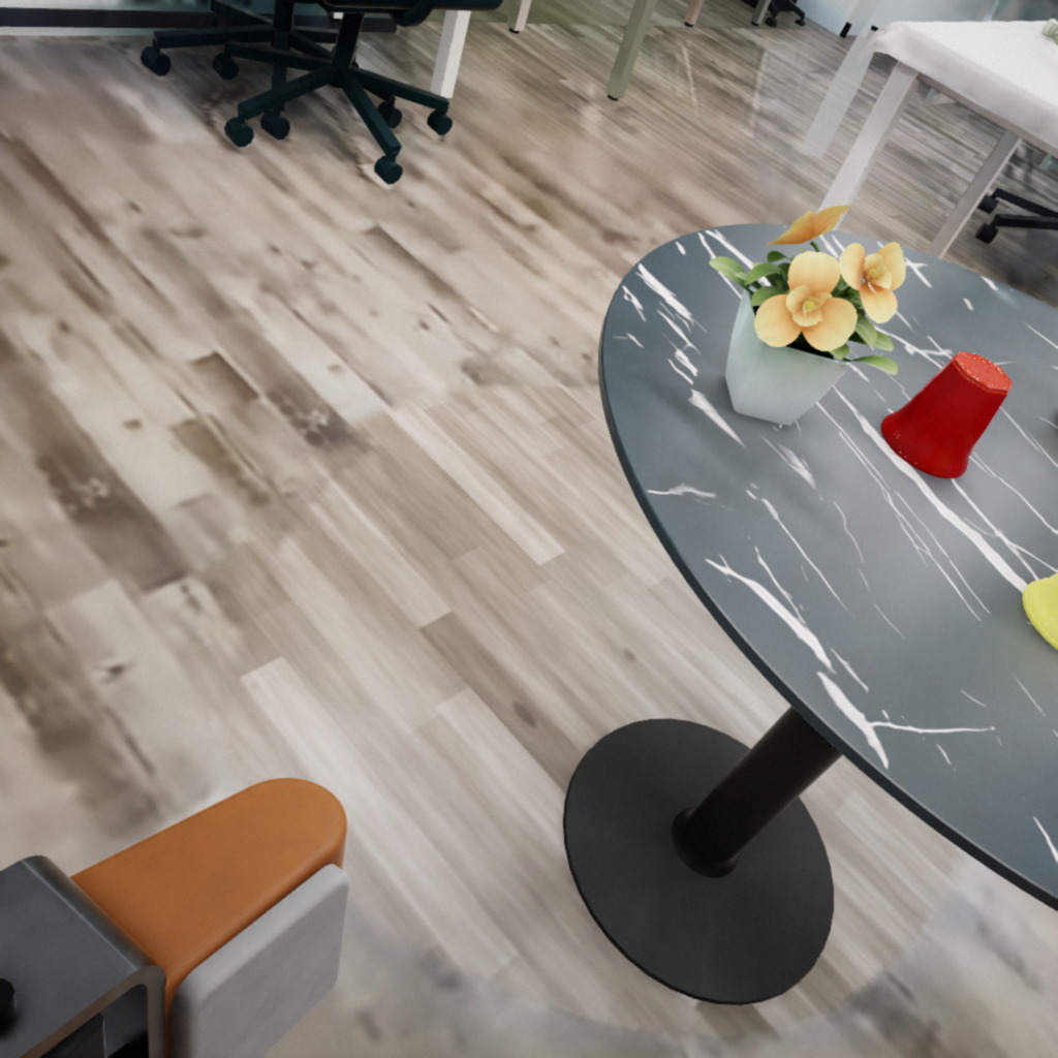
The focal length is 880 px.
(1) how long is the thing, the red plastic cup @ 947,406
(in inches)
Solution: 3.8 inches
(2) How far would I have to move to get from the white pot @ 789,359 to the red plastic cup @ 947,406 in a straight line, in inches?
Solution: 5.6 inches
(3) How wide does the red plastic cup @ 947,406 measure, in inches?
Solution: 2.2 inches
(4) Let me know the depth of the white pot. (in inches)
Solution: 24.4 inches
